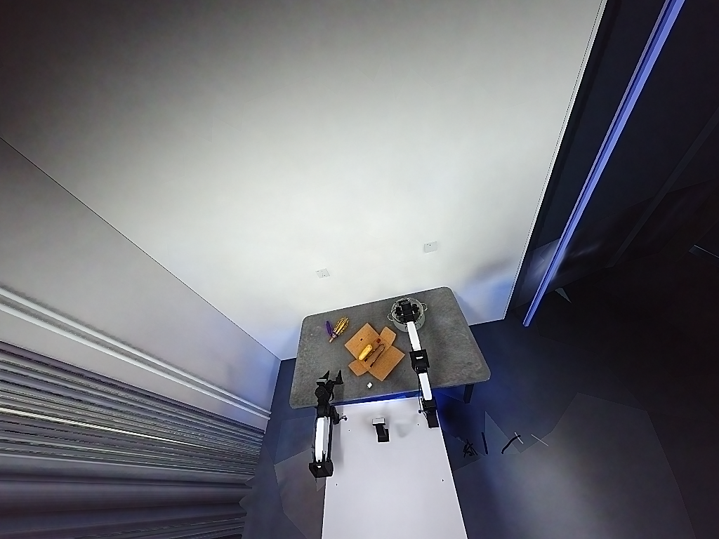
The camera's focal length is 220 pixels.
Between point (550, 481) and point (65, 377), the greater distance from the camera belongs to point (550, 481).
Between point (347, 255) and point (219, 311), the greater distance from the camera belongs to point (219, 311).
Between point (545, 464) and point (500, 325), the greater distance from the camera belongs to point (500, 325).
